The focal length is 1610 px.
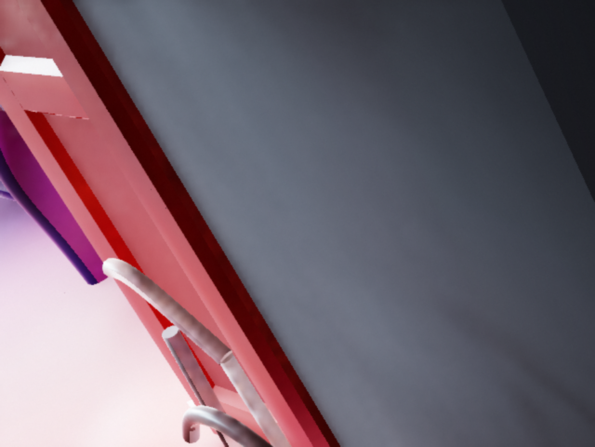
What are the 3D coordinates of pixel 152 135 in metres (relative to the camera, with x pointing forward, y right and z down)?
(1.698, -0.153, -0.093)

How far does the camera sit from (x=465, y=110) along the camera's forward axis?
1235 millimetres

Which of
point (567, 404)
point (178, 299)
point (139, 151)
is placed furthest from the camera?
point (178, 299)

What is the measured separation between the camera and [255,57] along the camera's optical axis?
142.1cm

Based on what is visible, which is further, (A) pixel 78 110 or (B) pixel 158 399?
(B) pixel 158 399

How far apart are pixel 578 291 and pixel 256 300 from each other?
567mm

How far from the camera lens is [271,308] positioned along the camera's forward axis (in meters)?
1.769

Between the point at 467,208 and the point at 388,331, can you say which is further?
the point at 388,331

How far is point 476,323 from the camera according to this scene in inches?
57.05

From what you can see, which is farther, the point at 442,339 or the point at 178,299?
the point at 178,299

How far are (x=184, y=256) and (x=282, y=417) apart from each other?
24.8cm

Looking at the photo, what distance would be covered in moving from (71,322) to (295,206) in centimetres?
114.1

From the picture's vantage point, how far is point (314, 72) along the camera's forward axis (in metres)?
1.362

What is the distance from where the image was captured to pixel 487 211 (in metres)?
1.309

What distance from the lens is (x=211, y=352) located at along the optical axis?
1.467 metres

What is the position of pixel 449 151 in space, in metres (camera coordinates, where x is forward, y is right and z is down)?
(1.290, 0.122, -0.058)

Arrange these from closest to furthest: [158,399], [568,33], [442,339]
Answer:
1. [568,33]
2. [442,339]
3. [158,399]

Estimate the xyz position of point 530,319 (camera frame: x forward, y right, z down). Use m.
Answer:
(1.374, 0.199, 0.082)

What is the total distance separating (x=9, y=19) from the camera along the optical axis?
5.713 ft

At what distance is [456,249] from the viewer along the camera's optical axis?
138.6 centimetres

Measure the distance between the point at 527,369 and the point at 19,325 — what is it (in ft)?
4.722

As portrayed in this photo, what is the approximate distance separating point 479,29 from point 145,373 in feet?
4.336

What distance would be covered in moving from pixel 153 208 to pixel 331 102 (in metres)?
0.438
